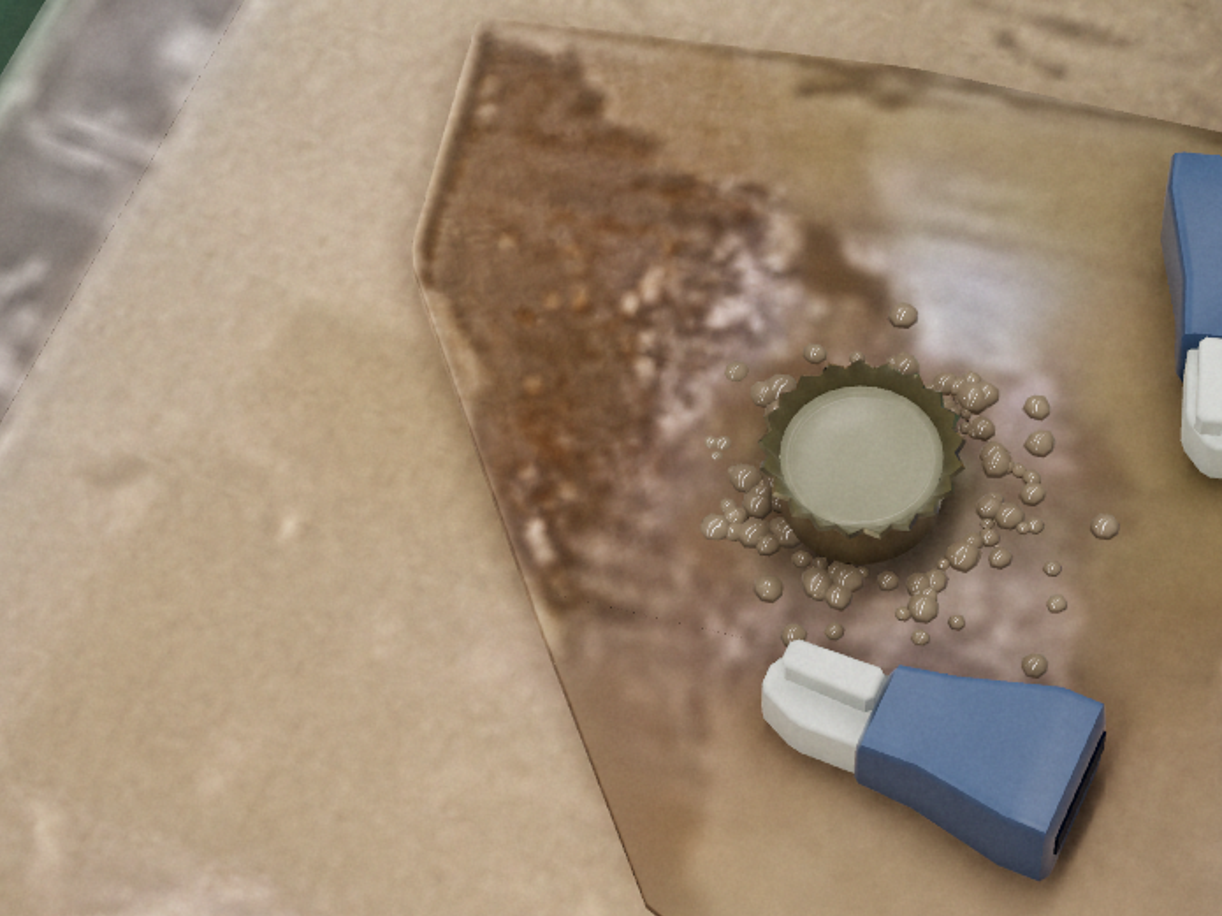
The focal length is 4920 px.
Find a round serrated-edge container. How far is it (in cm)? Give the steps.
Pixel: (839, 475)
Edges: (822, 371), (911, 548)
Span in the image = √((911 - 822)² + (548 - 371)²) = 198 px
Actual span ≈ 3.0 cm
Distance = focal length × actual span / span in the image = 4920 × 3.0 / 198 = 74.5 cm
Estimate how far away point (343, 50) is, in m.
0.80
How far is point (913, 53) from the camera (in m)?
0.80
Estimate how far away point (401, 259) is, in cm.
77.9
